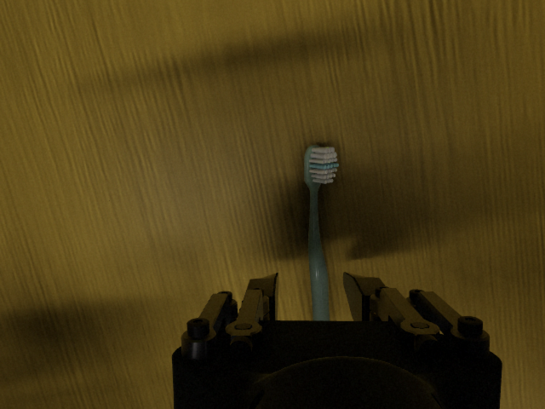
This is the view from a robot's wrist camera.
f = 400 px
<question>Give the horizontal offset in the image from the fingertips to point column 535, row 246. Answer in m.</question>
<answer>right: 0.140m</answer>
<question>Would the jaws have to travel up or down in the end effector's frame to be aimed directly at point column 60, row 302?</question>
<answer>down</answer>
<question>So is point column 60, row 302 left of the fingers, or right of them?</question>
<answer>left</answer>
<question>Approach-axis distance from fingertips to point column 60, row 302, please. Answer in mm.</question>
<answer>~33mm</answer>
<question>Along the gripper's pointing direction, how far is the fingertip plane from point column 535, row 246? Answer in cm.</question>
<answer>~2.6cm</answer>
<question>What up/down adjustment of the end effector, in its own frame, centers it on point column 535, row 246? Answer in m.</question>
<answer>up: 0.014m</answer>
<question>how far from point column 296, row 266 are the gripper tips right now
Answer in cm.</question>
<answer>~3.0cm</answer>
